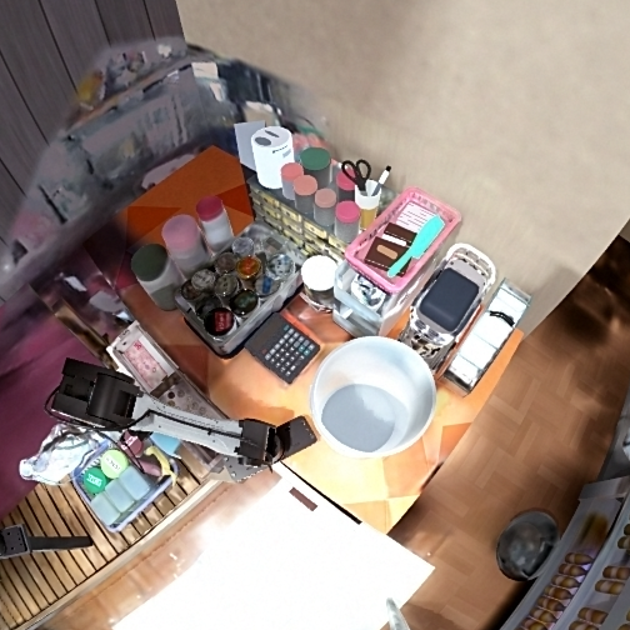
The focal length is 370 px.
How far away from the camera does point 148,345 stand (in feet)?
3.356

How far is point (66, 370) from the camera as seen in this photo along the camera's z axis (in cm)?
49.6

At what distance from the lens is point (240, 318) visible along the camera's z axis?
2.738 feet

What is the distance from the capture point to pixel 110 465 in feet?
3.404

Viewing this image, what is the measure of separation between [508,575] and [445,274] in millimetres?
1343

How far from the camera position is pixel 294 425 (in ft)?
2.546

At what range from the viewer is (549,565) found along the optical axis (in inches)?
44.46

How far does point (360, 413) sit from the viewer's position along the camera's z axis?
798 mm

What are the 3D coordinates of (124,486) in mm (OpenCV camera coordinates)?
(-589, 570, 1000)

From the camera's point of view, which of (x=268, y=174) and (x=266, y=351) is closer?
(x=268, y=174)

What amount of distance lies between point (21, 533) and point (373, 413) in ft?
3.066

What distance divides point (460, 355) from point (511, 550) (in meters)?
1.215

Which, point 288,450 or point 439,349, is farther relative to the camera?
point 439,349

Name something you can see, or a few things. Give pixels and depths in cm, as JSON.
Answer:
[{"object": "dark grey calculator", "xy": [295, 351], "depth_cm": 86.2}, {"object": "jar", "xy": [186, 231], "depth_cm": 80.7}, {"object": "large white container", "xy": [395, 408], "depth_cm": 78.7}, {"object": "white rectangular box", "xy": [476, 350], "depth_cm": 74.7}]

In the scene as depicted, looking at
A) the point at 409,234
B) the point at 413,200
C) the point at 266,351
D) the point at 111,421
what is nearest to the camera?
the point at 111,421

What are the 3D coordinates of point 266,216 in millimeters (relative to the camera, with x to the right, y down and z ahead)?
(-123, -249, 920)

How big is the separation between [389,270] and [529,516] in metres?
1.382

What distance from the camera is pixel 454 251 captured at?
2.599 ft
